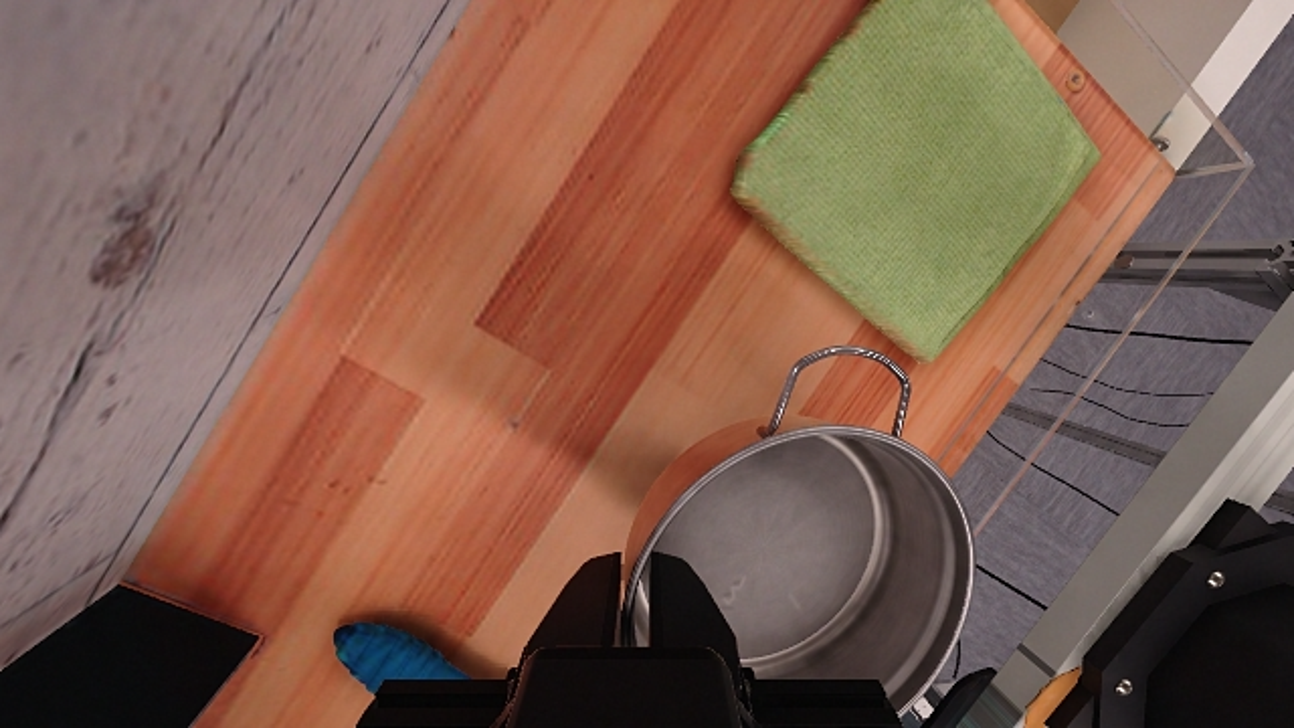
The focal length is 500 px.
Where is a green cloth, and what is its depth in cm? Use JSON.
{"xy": [918, 193], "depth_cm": 18.1}
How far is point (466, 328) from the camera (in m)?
0.17
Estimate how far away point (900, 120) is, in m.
0.17
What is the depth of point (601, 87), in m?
0.16
